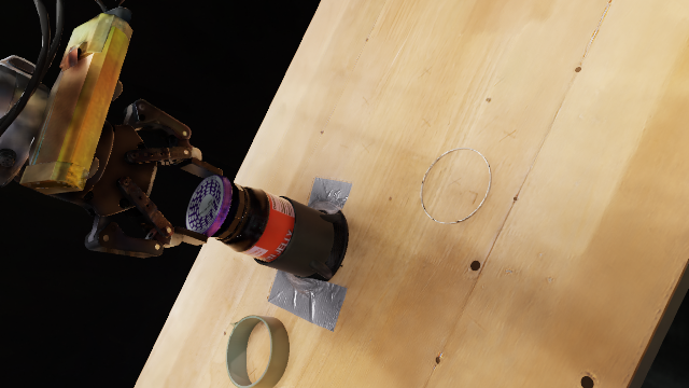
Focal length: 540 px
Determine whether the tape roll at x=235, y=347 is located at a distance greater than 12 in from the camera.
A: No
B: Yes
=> B
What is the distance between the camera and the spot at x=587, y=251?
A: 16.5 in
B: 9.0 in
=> A
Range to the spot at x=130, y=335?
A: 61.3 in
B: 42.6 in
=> B
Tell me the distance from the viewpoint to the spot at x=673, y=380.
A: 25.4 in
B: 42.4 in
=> B
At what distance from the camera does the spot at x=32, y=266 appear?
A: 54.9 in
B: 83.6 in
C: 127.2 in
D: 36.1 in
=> D
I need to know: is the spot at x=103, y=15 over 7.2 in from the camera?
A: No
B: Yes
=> B
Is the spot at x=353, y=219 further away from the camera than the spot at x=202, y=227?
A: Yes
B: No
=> A
